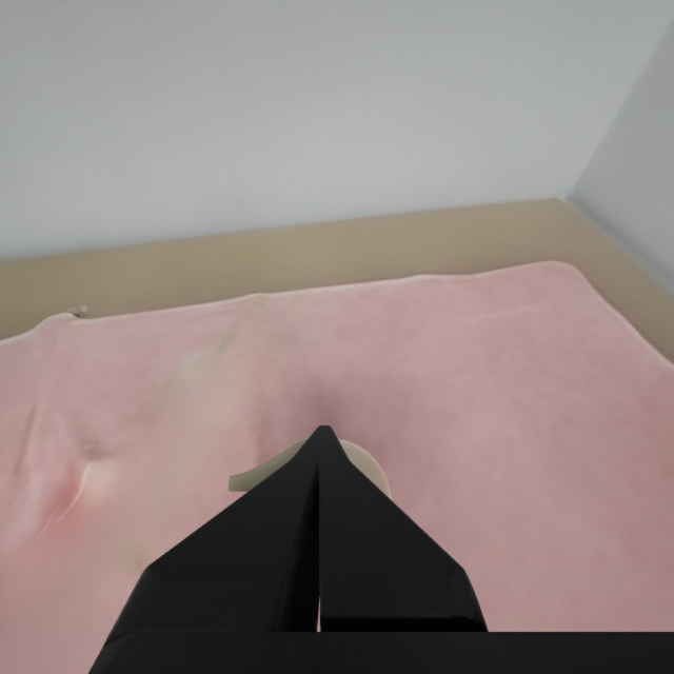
Depth reading at the point at 246,309? 399 mm
Report the depth value at the point at 127,160. 404 mm
Estimate how far from the lens the point at 618,583 is. 227 mm
Estimate depth: the point at 619,598. 222 mm
How much distance lies between the point at 618,583 and the point at 510,92, point to point? 546 mm
How far back from the point at 414,483 is the point at 510,92 along the optical axis? 164 mm
Now find how far the point at 246,309 is from the point at 414,483. 268 mm
What's the 3D distance the point at 127,160 to the point at 312,166? 233 mm
